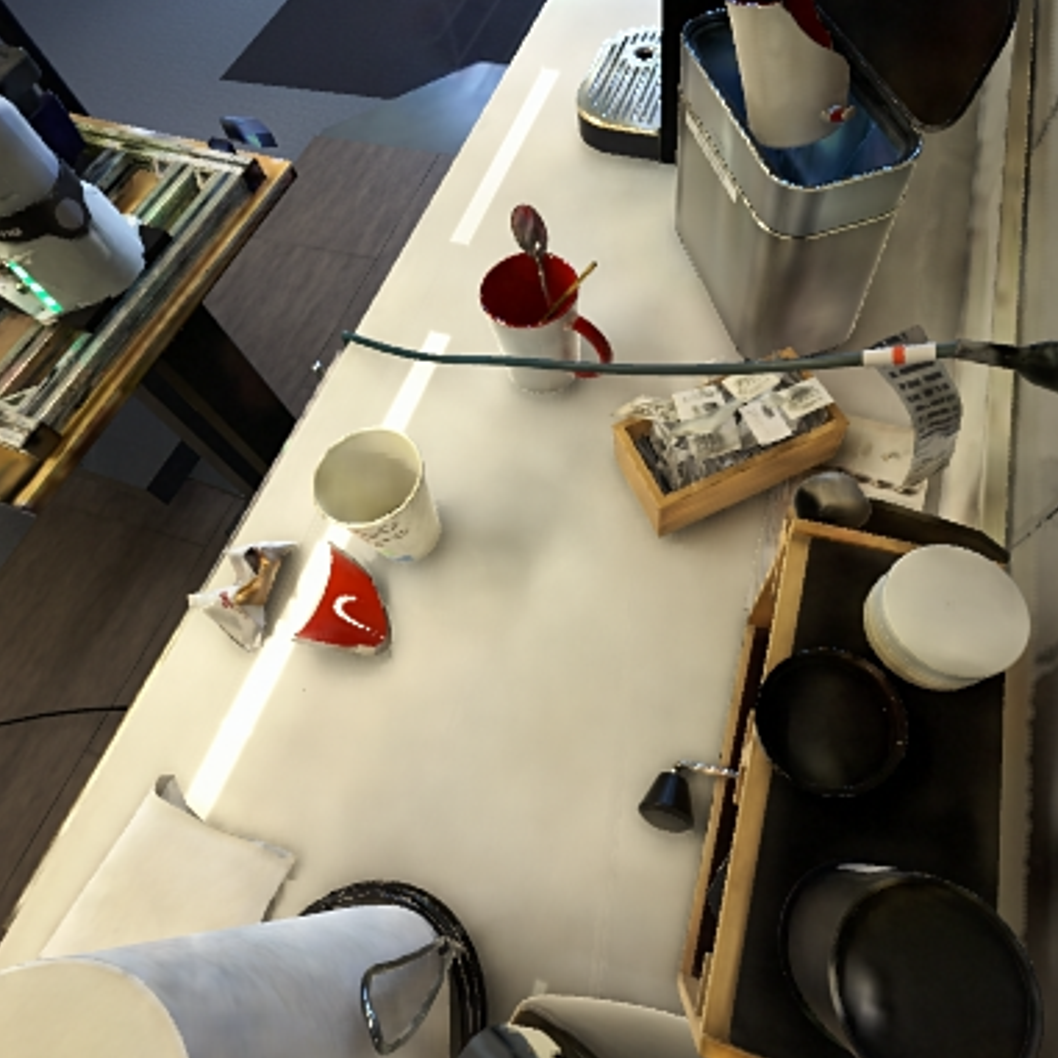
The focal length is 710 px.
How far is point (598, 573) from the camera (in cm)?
61.3
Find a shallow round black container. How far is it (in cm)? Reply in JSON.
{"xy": [803, 731], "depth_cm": 35.4}
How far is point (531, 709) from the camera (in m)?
0.564
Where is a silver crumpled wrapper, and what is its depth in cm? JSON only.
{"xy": [242, 615], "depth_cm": 60.1}
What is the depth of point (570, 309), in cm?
61.8
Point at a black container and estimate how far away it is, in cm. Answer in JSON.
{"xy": [914, 1001], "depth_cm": 24.0}
